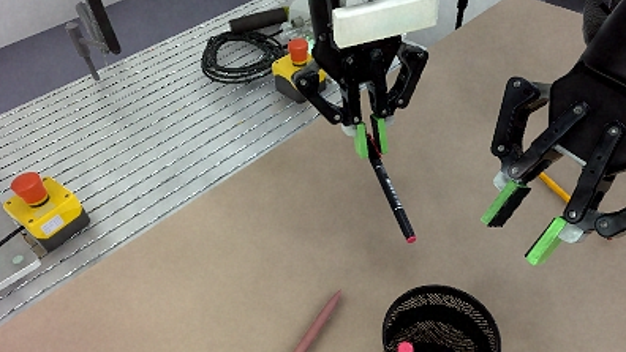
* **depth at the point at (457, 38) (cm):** 80
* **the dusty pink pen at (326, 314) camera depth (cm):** 46
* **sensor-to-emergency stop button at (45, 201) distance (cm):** 71
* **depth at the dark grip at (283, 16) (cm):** 109
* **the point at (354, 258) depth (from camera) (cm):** 51
